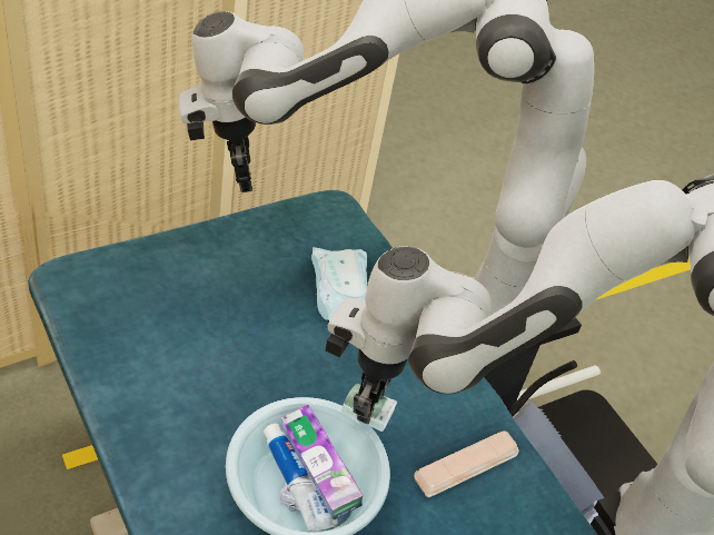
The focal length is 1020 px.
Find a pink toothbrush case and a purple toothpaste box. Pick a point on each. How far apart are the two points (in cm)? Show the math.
Pink toothbrush case: at (464, 468), depth ≈ 172.8 cm
Purple toothpaste box: at (304, 426), depth ≈ 165.9 cm
Offset across the image ≈ 28.2 cm
Depth offset = 172.8 - 165.9 = 6.9 cm
Straight-line distance = √(offset across the image² + depth offset²) = √(28.2² + 6.9²) = 29.0 cm
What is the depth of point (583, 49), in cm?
156.1
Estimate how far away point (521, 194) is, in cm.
167.3
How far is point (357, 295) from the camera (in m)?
1.937
